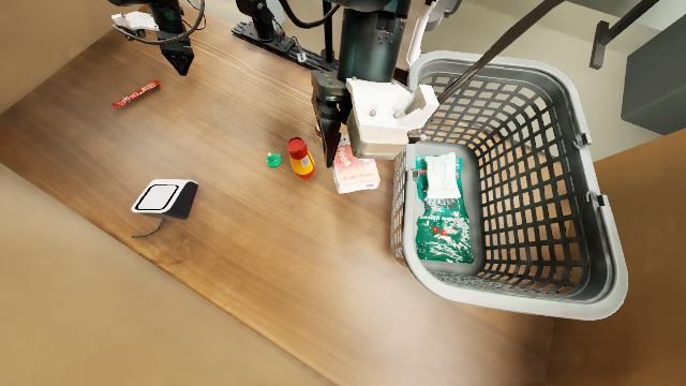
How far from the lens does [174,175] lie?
62.1cm

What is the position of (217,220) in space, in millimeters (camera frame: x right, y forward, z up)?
(-339, 580, -74)

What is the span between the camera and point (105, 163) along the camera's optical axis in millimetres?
630

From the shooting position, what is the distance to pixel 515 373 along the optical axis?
47.9cm

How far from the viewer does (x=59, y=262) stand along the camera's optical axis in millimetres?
356

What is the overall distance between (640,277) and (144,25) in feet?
3.808

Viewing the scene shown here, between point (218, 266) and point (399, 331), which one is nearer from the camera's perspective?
point (399, 331)

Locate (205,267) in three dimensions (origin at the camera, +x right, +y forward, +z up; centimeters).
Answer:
(-34.6, 54.1, -18.7)

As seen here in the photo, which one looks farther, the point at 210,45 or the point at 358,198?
the point at 210,45

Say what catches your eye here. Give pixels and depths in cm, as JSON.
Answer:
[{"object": "barcode scanner", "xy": [155, 198], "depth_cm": 53.8}, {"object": "red package", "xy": [135, 93], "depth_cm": 69.6}, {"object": "plastic basket", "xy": [590, 205], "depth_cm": 32.9}]

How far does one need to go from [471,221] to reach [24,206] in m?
1.035

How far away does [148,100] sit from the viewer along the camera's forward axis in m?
0.706

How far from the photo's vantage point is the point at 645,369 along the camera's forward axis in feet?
1.161

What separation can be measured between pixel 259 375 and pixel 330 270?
0.238 meters

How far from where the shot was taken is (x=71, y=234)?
0.466 metres

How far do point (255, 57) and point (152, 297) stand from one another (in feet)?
2.561

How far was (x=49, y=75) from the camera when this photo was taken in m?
0.731

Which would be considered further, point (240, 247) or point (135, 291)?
point (240, 247)
